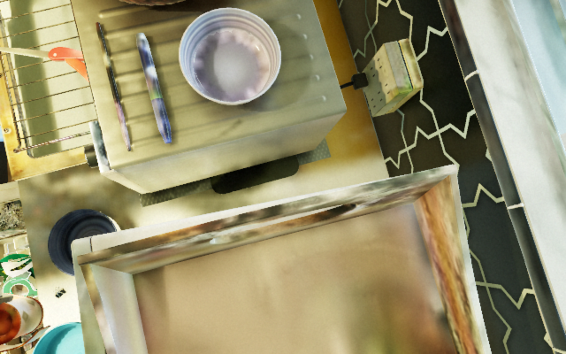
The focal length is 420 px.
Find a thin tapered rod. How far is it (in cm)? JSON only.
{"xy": [103, 52], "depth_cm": 50.4}
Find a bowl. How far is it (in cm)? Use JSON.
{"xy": [228, 51], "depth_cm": 52.4}
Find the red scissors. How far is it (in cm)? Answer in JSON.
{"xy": [77, 56], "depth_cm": 61.2}
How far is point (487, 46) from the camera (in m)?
0.48
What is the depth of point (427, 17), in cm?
54.1
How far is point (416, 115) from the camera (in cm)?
63.0
